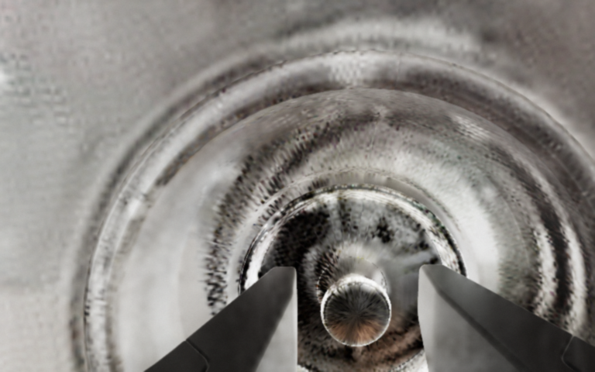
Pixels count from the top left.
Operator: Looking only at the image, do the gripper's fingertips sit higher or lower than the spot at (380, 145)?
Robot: lower
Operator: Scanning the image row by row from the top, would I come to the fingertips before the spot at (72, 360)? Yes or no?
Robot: yes
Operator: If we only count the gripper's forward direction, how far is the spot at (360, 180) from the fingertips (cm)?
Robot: 1.6cm
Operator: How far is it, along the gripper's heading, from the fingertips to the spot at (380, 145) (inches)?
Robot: 0.4in
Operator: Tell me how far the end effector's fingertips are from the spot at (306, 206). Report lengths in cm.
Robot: 1.9cm
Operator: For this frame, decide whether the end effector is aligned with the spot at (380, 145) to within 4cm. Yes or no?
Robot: yes
